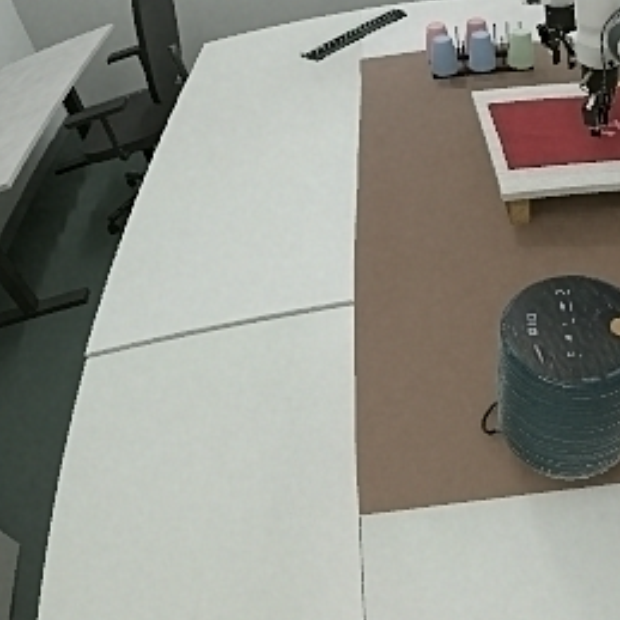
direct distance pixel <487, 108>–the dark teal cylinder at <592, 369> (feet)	3.1
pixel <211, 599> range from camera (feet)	3.3
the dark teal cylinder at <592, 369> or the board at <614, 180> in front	dark teal cylinder
